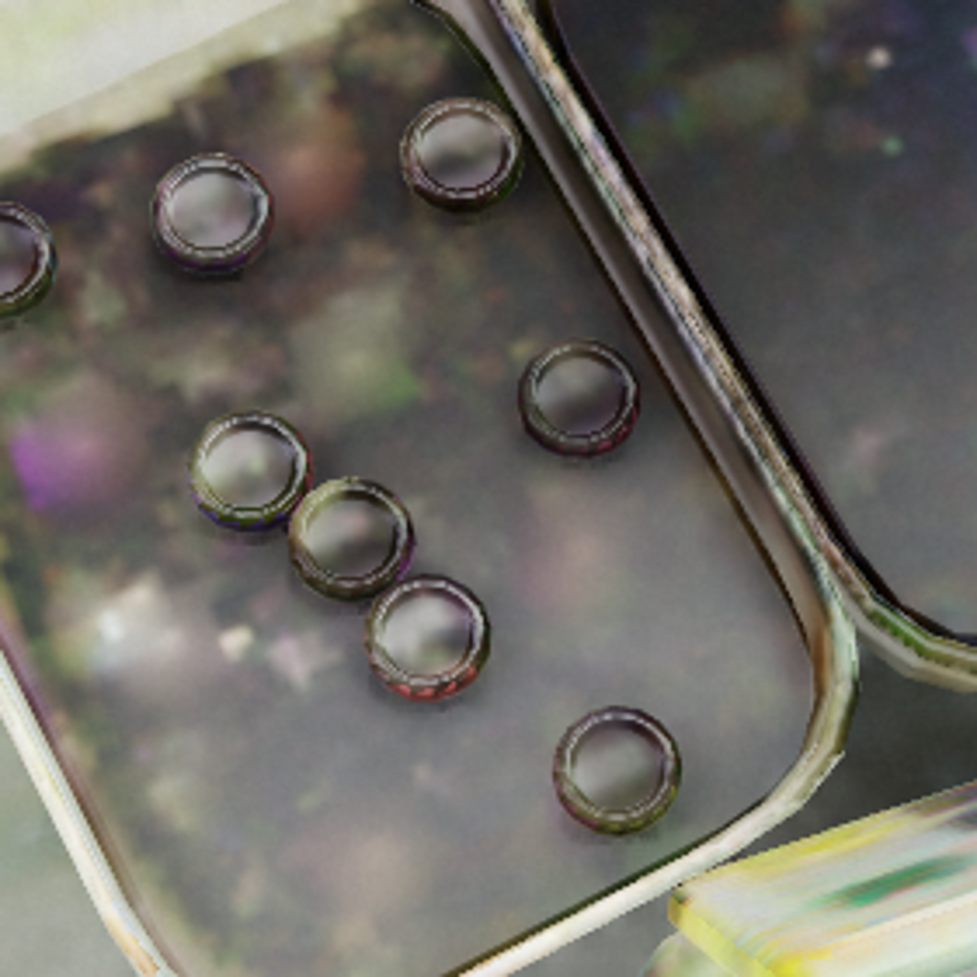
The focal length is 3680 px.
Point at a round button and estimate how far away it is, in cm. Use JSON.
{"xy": [599, 391], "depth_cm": 40.9}
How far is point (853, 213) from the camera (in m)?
0.41
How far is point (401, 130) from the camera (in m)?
0.42
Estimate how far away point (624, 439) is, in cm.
40.8
